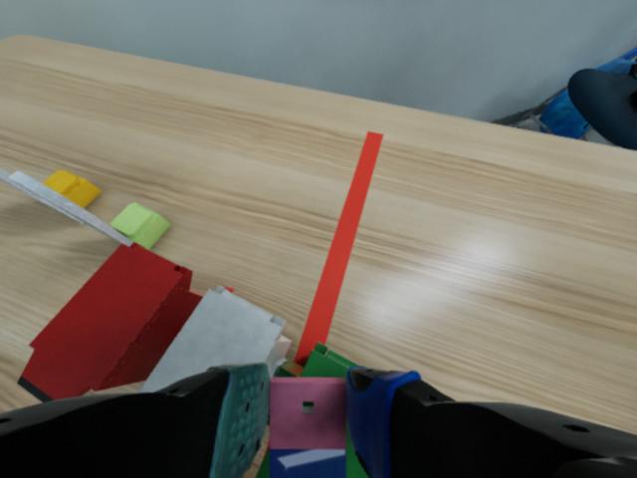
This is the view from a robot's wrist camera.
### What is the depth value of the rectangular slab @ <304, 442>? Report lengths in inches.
About 2.9 in from the camera.

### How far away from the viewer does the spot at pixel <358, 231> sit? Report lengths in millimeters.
Estimated at 222 mm.

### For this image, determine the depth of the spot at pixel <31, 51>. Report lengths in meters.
It's roughly 0.366 m from the lens.

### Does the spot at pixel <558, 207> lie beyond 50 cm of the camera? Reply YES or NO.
NO

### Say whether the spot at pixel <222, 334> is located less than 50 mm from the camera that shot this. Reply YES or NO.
NO

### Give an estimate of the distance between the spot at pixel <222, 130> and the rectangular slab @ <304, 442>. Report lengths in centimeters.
Somewhere around 31.9 cm.

